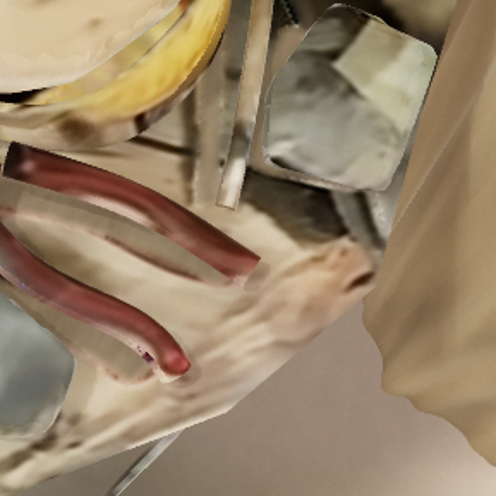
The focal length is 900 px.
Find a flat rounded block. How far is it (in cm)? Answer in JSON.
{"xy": [318, 127], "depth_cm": 39.7}
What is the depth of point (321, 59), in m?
0.396
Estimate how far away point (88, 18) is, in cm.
32.8
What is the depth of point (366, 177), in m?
0.407
